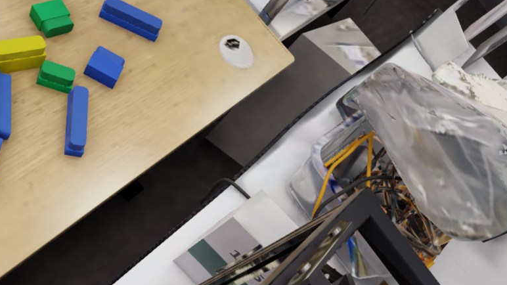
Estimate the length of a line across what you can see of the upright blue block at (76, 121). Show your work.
True size ≈ 13.1 cm
Opposite edges: (74, 156), (79, 86)
Size in pixels = √((79 − 74)² + (156 − 86)²) = 70 px
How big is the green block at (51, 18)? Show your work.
True size ≈ 7.1 cm
Opposite edges: (34, 23), (70, 13)
Size in pixels = √((70 − 34)² + (23 − 13)²) = 37 px
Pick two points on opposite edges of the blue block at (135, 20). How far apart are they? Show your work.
True size ≈ 12.5 cm
Opposite edges: (102, 5), (158, 31)
Size in pixels = √((158 − 102)² + (31 − 5)²) = 62 px
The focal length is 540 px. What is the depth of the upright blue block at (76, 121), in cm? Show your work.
Distance from the camera = focal length × true size / size in pixels = 540 × 13.1 / 70 = 101.1 cm
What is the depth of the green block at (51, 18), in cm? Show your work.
Distance from the camera = focal length × true size / size in pixels = 540 × 7.1 / 37 = 103.6 cm
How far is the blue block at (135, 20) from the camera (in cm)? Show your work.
Distance from the camera = focal length × true size / size in pixels = 540 × 12.5 / 62 = 108.9 cm
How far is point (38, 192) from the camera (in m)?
0.926
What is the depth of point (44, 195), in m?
0.929
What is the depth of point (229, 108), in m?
1.179
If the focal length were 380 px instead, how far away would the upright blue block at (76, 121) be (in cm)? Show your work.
Distance from the camera = focal length × true size / size in pixels = 380 × 13.1 / 70 = 71.1 cm
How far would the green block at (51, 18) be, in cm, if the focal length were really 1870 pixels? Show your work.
Distance from the camera = focal length × true size / size in pixels = 1870 × 7.1 / 37 = 358.8 cm
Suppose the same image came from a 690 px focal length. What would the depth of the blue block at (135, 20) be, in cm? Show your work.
Distance from the camera = focal length × true size / size in pixels = 690 × 12.5 / 62 = 139.1 cm
